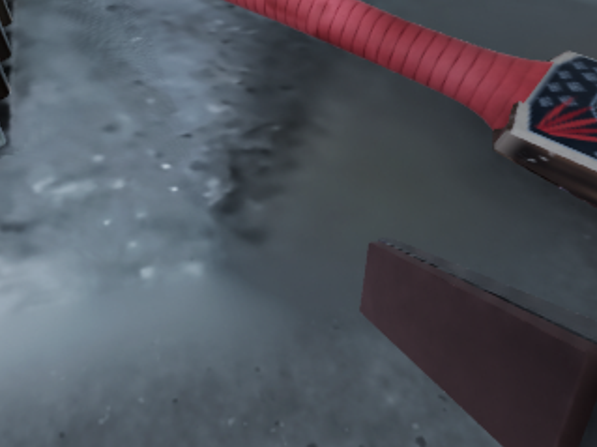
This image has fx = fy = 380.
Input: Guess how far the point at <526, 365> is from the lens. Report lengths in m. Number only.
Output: 0.059
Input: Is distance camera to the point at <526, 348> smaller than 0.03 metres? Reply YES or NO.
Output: NO.
